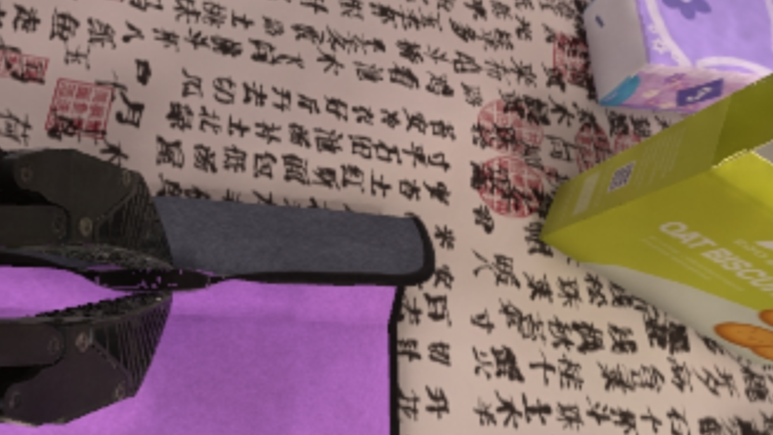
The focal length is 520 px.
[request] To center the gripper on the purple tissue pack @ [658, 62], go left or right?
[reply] Confirmed: right.
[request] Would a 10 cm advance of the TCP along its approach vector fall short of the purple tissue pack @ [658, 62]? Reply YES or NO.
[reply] YES
